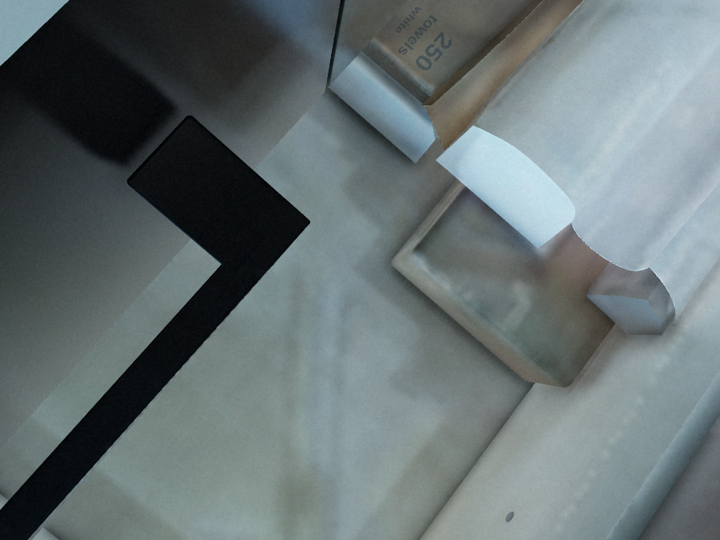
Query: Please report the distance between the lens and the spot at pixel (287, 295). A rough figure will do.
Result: about 47 centimetres
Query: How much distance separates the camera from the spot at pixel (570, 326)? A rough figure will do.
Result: about 40 centimetres
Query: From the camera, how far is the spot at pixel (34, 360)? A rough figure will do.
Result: about 18 centimetres
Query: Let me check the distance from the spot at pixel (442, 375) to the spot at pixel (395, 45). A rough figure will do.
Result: about 25 centimetres
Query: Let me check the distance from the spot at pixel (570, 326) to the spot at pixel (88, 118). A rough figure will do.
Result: about 36 centimetres
